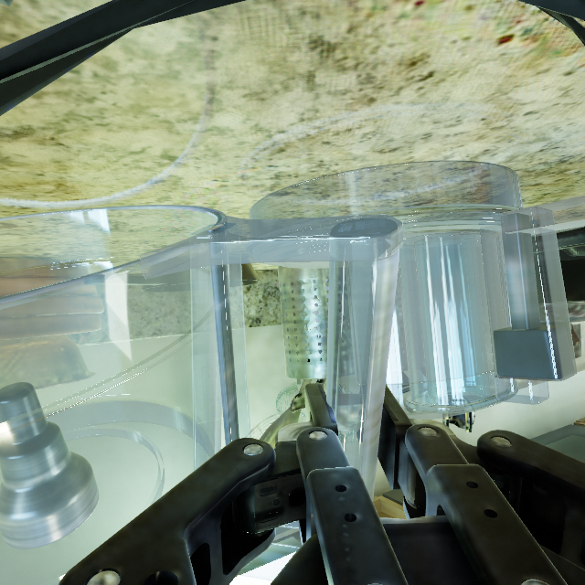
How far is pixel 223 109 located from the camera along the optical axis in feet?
0.509

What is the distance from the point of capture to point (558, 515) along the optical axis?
0.367ft

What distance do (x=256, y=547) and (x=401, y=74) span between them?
0.147 meters

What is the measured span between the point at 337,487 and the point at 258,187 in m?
0.197

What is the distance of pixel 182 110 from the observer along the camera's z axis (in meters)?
0.153

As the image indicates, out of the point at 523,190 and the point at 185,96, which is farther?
the point at 523,190

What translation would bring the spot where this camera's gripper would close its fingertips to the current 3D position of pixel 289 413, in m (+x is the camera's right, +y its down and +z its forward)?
(-0.025, 0.136, 0.477)

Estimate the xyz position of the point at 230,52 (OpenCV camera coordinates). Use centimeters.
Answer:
(-1.7, -6.7, 12.2)

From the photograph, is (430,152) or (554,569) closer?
(554,569)

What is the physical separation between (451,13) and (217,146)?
107mm

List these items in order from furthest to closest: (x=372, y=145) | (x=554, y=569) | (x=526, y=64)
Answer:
(x=372, y=145) > (x=526, y=64) > (x=554, y=569)

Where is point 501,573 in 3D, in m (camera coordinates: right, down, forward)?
(0.034, 0.046, 0.071)

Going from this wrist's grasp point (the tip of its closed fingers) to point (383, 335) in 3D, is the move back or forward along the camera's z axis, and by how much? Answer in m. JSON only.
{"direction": "back", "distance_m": 0.038}

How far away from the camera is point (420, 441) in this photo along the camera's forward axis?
4.65 inches

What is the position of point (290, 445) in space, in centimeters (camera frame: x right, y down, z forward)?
(-0.1, 4.5, 12.8)

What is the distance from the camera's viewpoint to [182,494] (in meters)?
0.097

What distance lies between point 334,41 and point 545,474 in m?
0.125

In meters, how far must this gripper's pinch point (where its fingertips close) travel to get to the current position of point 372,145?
0.120

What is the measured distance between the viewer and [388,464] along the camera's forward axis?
0.459ft

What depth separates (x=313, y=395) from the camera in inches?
6.04

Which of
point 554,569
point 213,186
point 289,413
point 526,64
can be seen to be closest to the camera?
point 554,569

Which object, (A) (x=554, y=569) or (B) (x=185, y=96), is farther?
(B) (x=185, y=96)

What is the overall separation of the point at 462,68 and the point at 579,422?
4.853 feet

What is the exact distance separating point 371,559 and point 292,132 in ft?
0.512

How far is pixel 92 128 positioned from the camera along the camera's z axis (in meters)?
0.162

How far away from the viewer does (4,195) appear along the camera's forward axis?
9.11 inches

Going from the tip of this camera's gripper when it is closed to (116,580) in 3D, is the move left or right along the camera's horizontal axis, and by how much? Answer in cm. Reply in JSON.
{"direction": "left", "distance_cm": 5.1}
